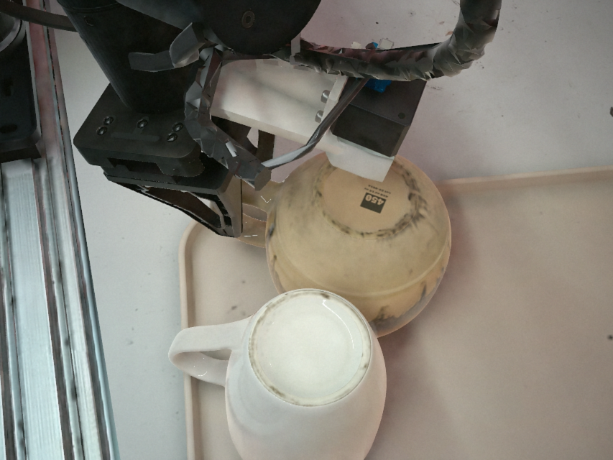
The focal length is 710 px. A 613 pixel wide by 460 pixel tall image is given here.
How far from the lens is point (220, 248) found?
0.443m

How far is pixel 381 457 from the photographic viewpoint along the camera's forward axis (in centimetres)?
38.1

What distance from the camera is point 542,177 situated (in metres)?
0.463

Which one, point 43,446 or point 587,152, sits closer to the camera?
point 43,446

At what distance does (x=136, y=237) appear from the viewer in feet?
1.472

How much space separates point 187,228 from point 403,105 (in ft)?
0.628

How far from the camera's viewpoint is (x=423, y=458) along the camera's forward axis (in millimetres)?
382

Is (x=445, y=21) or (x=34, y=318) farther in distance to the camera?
(x=445, y=21)

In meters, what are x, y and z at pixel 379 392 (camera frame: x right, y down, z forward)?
(0.033, 0.073, 0.319)

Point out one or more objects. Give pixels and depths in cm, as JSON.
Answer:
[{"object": "white mug", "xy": [281, 381], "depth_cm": 29.8}]

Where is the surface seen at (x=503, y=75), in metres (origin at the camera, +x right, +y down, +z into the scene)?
(0.147, -0.115, 0.529)

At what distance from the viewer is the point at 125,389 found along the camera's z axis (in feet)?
1.309

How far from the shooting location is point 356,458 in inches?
13.84

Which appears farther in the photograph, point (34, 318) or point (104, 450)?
point (34, 318)

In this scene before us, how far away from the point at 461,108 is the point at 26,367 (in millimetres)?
335

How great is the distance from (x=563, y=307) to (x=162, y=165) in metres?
0.262

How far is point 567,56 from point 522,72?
41 millimetres

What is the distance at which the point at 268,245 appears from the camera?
1.250 feet
